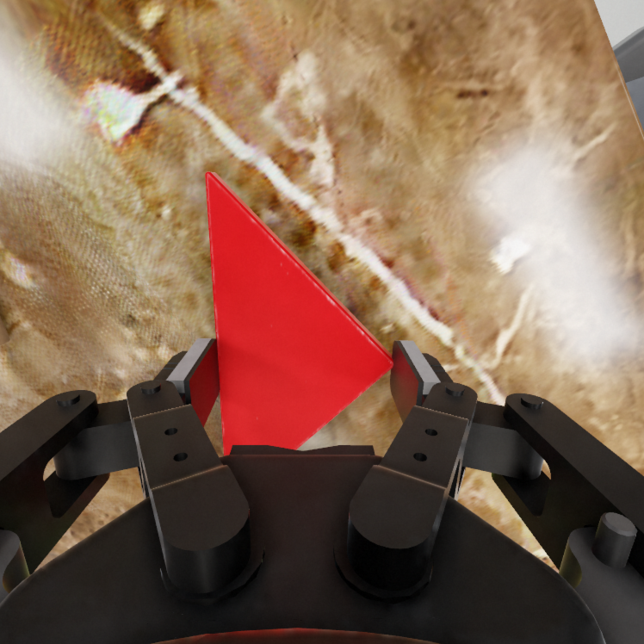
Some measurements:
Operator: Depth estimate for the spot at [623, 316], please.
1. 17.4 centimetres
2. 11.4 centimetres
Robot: 1
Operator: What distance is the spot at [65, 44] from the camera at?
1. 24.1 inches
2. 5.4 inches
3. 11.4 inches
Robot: 2
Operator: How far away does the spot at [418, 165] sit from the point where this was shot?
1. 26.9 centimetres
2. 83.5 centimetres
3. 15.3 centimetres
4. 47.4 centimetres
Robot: 3
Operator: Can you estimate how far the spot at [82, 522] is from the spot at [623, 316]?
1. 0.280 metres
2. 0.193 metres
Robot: 1
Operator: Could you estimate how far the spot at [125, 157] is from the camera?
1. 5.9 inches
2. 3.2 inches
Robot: 1
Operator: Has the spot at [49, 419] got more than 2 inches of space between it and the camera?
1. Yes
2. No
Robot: 1
